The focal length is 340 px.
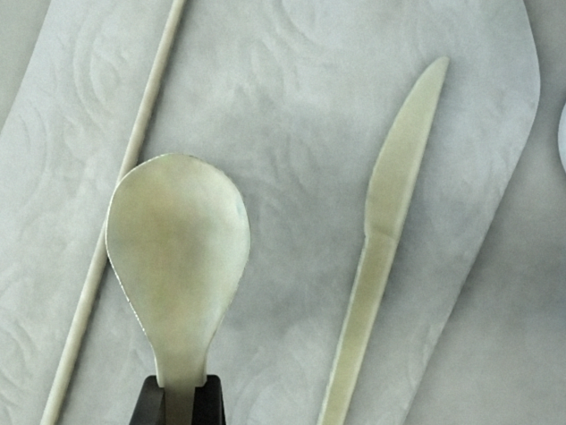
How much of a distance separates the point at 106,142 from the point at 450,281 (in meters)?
0.138

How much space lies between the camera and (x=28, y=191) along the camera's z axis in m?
0.109

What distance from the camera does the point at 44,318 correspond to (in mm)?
118

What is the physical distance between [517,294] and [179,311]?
0.434 feet

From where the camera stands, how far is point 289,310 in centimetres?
13.6

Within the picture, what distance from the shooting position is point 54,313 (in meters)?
0.118

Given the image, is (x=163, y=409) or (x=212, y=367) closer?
(x=163, y=409)

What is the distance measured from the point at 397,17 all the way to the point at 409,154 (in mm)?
49

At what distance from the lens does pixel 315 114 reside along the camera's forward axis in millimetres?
126

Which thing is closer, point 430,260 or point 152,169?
point 152,169

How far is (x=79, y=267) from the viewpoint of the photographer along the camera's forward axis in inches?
4.63

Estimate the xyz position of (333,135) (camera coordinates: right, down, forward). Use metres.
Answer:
(0.017, -0.029, 0.129)

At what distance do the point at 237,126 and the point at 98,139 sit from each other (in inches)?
1.98

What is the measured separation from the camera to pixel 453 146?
5.46 inches

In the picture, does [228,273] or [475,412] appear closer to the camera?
[228,273]

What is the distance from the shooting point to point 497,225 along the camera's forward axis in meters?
0.149

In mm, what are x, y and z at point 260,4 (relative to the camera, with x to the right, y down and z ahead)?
(-8, -74, 116)
